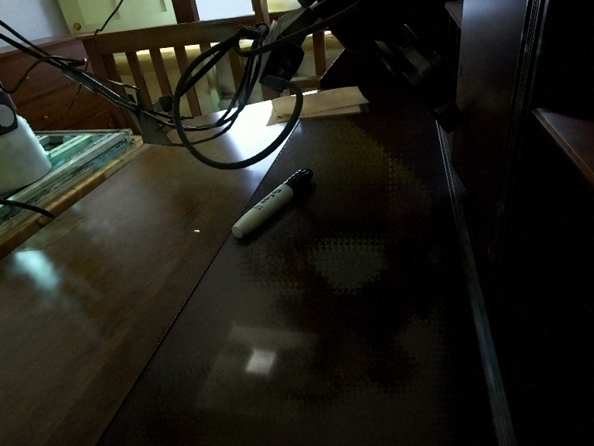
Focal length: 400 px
> what's the real distance the spot at (289, 310) to the brown paper at (317, 104)
No need to be exact.
Around 53 centimetres.
> Who's farther from the camera here, the brown paper at (317, 104) or the spot at (472, 418)?
It's the brown paper at (317, 104).
> Estimate the camera's range to the spot at (155, 106). No need to be exact.
It's about 30 centimetres away.
> Could you figure out which of the spot at (289, 310) and the spot at (315, 64) is farther away?
The spot at (315, 64) is further.
> Can you see whether the spot at (227, 293) or the spot at (569, 225) is farther from the camera?
the spot at (227, 293)
> Depth estimate for the spot at (575, 379), please. No need to be exact.
Roughly 17 centimetres from the viewpoint.
